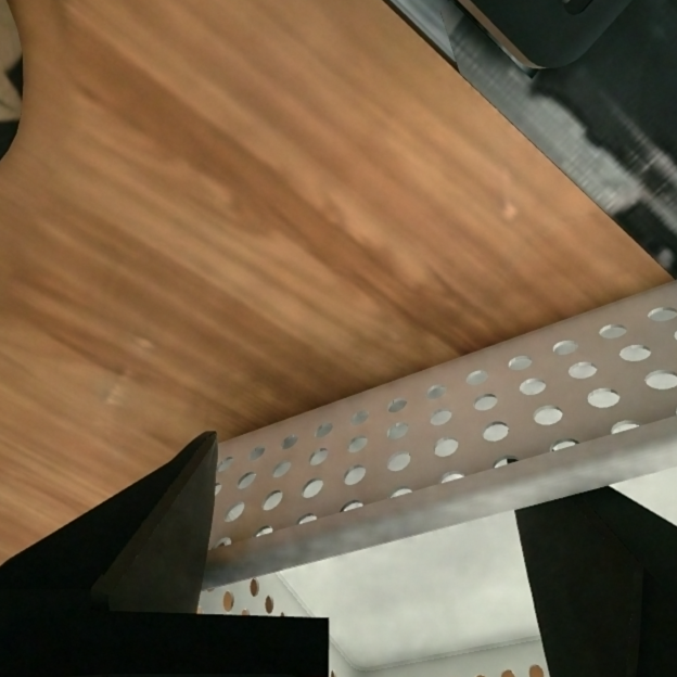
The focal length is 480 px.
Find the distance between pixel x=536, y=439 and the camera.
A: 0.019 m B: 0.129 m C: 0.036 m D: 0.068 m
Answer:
B
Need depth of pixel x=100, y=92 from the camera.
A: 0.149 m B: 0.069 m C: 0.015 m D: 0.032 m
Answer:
A
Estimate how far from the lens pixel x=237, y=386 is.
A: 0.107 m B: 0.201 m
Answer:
B
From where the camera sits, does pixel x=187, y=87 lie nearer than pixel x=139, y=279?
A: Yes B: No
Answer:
A
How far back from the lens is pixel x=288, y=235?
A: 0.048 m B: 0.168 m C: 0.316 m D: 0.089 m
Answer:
B
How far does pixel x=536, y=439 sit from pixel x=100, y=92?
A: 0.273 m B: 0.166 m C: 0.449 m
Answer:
B
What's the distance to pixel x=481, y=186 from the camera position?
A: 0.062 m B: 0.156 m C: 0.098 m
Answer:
B
